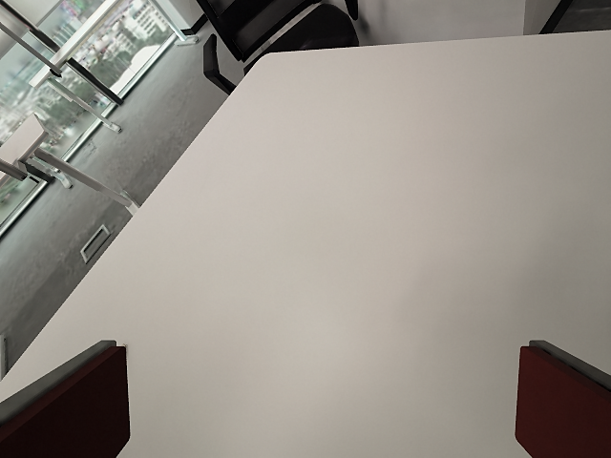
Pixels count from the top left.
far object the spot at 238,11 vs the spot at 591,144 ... spot at 238,11
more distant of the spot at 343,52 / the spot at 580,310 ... spot at 343,52
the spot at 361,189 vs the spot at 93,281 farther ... spot at 93,281
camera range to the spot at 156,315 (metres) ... 0.430
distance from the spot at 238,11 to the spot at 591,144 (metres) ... 1.427
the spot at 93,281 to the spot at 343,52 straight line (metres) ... 0.616
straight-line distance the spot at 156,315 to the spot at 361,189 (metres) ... 0.336
